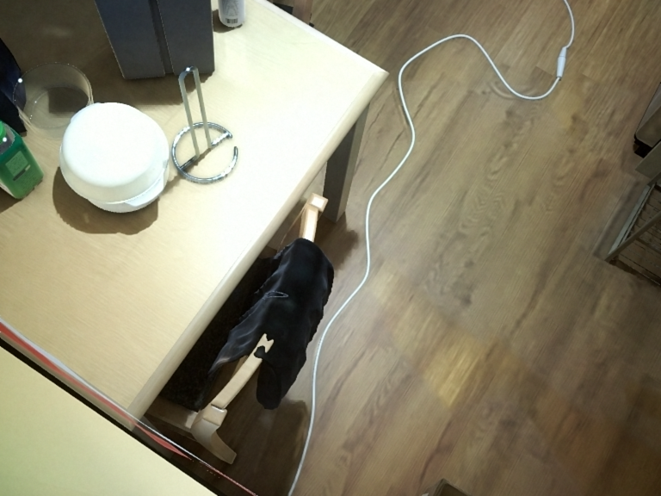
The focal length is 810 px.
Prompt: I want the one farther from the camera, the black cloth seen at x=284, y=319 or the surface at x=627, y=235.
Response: The surface at x=627, y=235.

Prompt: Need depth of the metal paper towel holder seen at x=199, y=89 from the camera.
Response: 4.7 feet.

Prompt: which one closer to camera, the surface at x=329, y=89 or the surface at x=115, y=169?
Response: The surface at x=115, y=169.

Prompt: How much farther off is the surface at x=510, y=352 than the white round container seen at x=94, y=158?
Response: 2.9 feet.

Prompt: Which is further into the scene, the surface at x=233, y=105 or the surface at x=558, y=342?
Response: The surface at x=558, y=342.

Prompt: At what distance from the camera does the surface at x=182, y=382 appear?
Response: 5.8 feet.

